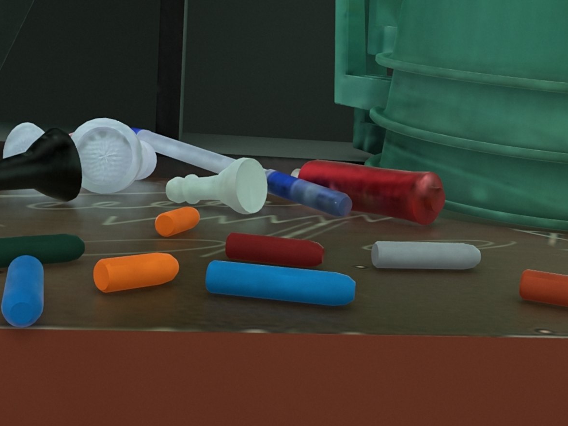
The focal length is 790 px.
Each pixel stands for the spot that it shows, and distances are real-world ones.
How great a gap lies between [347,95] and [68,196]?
16.3 cm

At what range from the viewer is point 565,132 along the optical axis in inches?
10.98

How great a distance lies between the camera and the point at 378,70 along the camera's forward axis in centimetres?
40.8

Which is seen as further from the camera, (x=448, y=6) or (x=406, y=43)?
(x=406, y=43)

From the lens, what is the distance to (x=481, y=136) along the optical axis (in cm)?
29.0

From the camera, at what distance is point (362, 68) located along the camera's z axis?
15.53 inches

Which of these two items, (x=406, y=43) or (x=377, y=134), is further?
(x=377, y=134)

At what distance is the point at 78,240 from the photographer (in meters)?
0.181

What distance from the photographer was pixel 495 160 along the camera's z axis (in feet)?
0.952

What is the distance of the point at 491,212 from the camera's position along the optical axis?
0.286 m

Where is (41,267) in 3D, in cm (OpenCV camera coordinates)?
(-4.7, 1.1, 15.5)

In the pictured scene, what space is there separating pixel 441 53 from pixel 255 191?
9.0 cm

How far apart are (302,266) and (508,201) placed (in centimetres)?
12.6

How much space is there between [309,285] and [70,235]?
0.196 ft

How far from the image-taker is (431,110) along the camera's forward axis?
11.99 inches

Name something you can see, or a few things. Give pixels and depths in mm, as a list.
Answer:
- white pawn (237, 186): 266 mm
- blue crayon (265, 283): 158 mm
- orange crayon (137, 269): 160 mm
- grey crayon (454, 256): 199 mm

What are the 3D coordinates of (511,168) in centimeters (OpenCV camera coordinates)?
(8.3, -1.6, 28.8)

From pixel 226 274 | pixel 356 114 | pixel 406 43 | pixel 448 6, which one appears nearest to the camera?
pixel 226 274
